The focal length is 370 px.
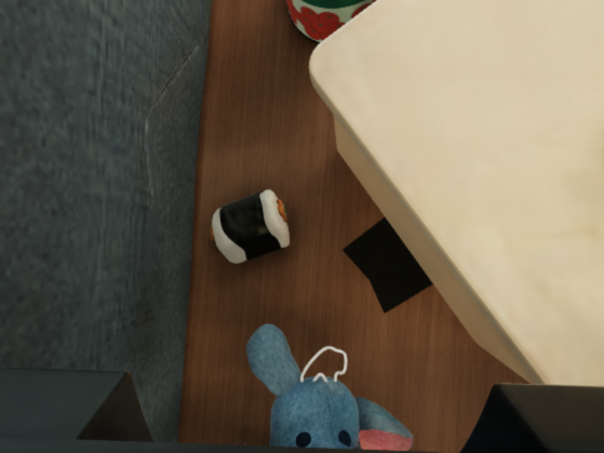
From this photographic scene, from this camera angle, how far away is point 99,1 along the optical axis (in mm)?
137

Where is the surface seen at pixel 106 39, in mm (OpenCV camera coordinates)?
(-76, -72, 141)

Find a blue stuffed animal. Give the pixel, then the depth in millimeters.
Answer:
(350,420), 133 millimeters

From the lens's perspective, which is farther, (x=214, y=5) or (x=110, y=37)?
(x=214, y=5)

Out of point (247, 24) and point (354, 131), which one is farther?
point (247, 24)

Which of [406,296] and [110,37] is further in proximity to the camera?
[406,296]

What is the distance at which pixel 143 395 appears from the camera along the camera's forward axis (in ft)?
0.602

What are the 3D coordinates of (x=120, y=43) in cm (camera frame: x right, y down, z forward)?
(-7.5, -7.5, 15.0)

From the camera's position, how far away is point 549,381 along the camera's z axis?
4.16 inches

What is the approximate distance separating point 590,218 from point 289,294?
14.7 centimetres

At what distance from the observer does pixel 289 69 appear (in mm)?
224

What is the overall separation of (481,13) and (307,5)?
0.344ft

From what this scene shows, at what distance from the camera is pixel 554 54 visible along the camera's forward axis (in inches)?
4.34

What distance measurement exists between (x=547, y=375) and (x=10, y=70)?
0.174 metres

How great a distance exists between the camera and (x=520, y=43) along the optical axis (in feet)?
0.366

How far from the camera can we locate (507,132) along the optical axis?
0.111 metres

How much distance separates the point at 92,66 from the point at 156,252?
9.0 centimetres

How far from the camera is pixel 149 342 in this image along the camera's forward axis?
7.35 inches
